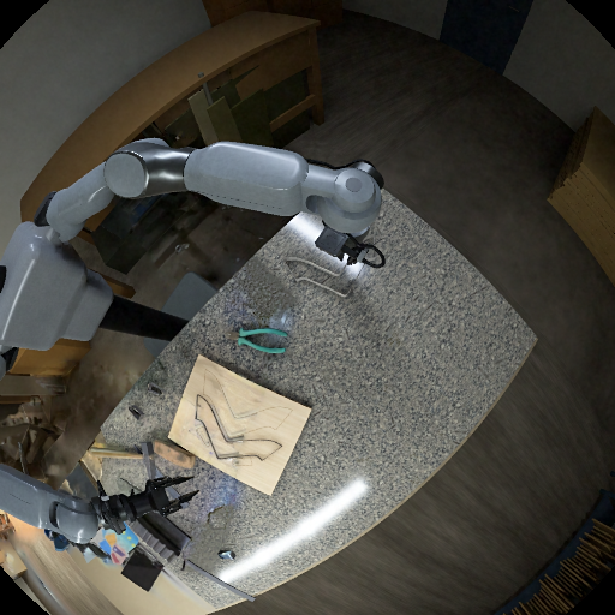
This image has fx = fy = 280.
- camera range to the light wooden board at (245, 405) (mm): 653
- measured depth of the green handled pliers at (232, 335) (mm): 692
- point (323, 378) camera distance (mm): 663
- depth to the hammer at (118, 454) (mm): 644
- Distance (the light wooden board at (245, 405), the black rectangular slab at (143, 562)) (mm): 841
